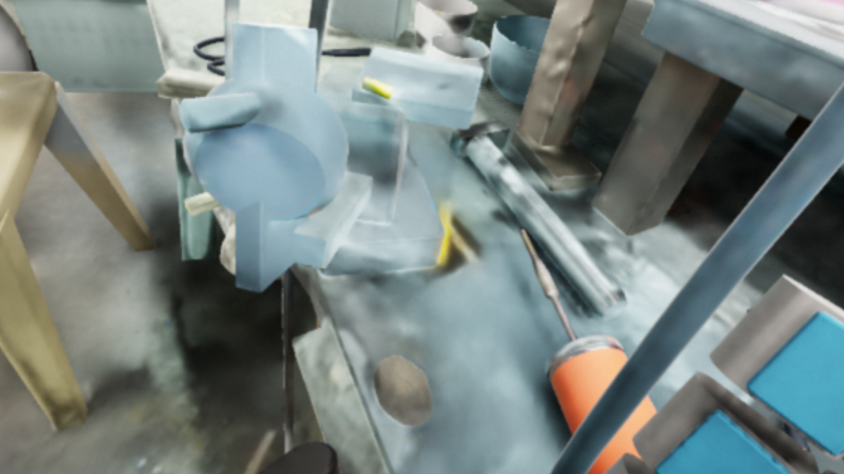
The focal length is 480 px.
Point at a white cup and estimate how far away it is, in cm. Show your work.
Pixel: (457, 20)
Edge pixels: (414, 22), (474, 22)
Size in pixels = 474 - 414 = 60 px
Real size ≈ 6.3 cm
Distance from the camera = focal length · real size / size in pixels = 480 · 6.3 / 60 = 50.4 cm
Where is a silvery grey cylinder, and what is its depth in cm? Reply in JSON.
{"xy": [588, 282], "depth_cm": 27.9}
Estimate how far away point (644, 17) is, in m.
0.78
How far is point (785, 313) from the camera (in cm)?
10.0
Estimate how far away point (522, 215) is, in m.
0.33
